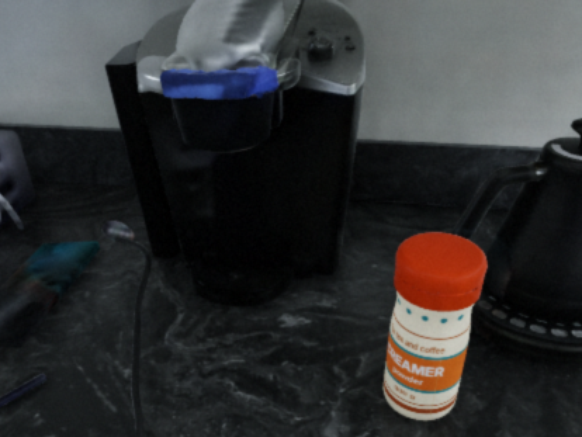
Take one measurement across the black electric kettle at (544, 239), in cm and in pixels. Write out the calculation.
Actual size ≈ 16.0 cm
Opposite edges: (532, 314), (557, 167)
Size in the image = sqrt((557 - 532)^2 + (314 - 167)^2) = 149 px
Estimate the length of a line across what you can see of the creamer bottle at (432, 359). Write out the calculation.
Actual size ≈ 6.9 cm
Opposite edges: (386, 351), (463, 365)
Size in the image = sqrt((463 - 386)^2 + (365 - 351)^2) = 78 px
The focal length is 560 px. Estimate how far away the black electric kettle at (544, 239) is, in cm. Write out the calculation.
Depth = focal length * actual size / size in the image = 560 * 16.0 / 149 = 60.1 cm
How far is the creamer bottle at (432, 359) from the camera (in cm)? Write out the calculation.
Depth = focal length * actual size / size in the image = 560 * 6.9 / 78 = 49.5 cm
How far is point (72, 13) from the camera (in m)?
0.84
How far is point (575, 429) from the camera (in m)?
0.52
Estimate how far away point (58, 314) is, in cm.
68.4
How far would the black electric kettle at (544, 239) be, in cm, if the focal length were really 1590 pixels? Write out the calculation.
Depth = focal length * actual size / size in the image = 1590 * 16.0 / 149 = 170.7 cm
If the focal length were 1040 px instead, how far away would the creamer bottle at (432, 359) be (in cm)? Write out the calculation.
Depth = focal length * actual size / size in the image = 1040 * 6.9 / 78 = 92.0 cm
